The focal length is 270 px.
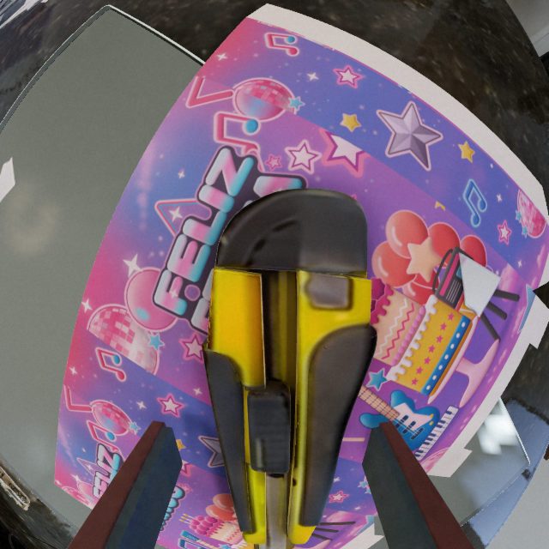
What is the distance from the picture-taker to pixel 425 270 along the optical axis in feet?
0.282

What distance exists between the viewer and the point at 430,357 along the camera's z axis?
8.9 centimetres

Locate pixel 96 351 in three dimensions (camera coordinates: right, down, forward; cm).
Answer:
(-7.0, 3.0, 8.9)

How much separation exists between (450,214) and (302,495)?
0.116m

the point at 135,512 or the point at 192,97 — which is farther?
the point at 192,97

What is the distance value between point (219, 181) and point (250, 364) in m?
0.057

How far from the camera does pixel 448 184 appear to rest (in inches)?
3.29

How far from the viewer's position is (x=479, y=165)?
0.083 meters

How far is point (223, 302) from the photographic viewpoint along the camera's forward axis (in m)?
0.069

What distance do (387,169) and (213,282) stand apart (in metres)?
0.068

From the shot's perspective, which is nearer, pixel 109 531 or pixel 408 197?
pixel 109 531

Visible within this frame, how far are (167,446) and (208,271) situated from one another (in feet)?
0.189

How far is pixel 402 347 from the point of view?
8.9 centimetres

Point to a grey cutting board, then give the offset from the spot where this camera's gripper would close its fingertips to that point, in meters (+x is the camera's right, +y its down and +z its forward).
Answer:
(91, 81), offset (-0.079, -0.141, -0.002)

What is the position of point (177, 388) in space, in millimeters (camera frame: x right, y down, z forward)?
(-36, 42, 90)

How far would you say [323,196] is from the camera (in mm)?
66

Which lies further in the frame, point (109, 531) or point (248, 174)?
point (248, 174)

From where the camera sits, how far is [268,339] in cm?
7.6
